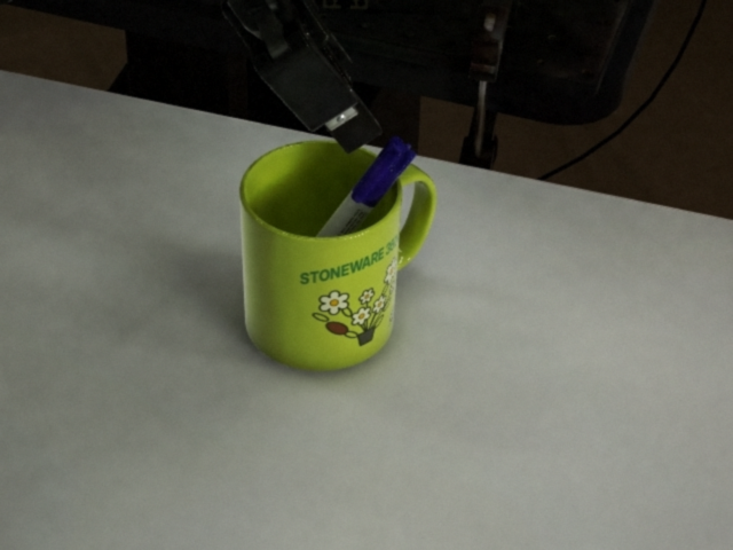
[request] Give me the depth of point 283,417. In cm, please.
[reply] 90.8
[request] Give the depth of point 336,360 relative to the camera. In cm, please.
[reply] 92.9
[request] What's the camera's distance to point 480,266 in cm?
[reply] 100.4
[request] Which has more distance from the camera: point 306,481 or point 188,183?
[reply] point 188,183
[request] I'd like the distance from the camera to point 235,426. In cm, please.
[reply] 90.2
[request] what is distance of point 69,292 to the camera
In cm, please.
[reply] 97.7
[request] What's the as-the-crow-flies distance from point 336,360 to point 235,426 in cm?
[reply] 6.8
